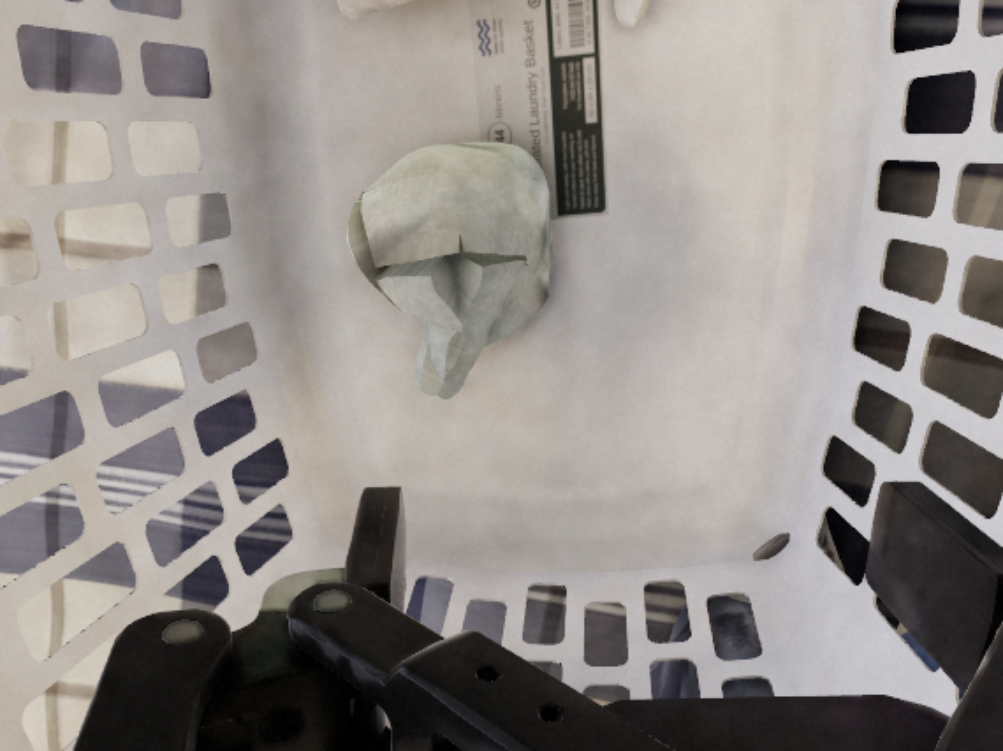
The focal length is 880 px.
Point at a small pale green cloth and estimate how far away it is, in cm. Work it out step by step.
Pixel: (472, 250)
Endpoints: (416, 149), (507, 335)
Apparent span = sqrt((507 - 416)^2 + (335 - 149)^2) = 207 px
Real span ≈ 10.1 cm
Distance from the camera = focal length * real span / apparent span = 880 * 10.1 / 207 = 42.9 cm
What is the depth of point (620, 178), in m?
0.435
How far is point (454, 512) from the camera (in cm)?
51.5
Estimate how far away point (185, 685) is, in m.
0.100
